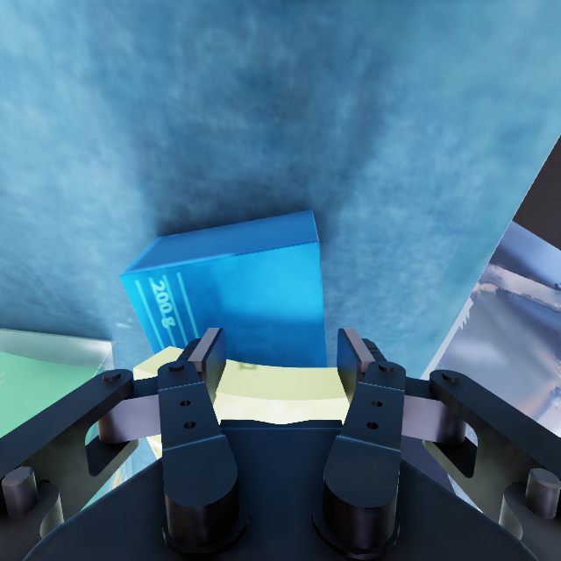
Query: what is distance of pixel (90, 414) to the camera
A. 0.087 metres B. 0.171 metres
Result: A
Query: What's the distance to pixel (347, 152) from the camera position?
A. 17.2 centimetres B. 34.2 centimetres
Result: A
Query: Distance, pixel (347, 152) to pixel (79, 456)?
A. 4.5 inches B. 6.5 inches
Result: B
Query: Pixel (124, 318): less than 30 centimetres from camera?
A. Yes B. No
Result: A
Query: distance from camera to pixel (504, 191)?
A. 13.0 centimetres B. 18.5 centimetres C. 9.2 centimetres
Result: B
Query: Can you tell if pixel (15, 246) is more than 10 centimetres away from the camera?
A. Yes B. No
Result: A
